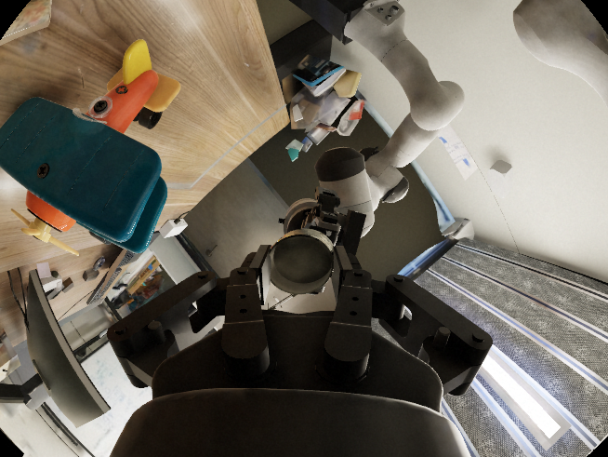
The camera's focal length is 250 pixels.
<question>Which is nearest the camera out of point [58, 215] and point [398, 40]?</question>
<answer>Point [58, 215] is nearer.</answer>
<question>Which is nearest the camera out of point [59, 316] and the toy airplane located at [60, 178]?</question>
<answer>The toy airplane located at [60, 178] is nearer.</answer>
<question>Which is nearest the camera out of point [396, 325] and point [247, 144]?</question>
<answer>Point [396, 325] is nearer.</answer>
<question>Which is nearest the camera out of point [52, 142] and point [85, 84]?</question>
<answer>Point [52, 142] is nearer.</answer>
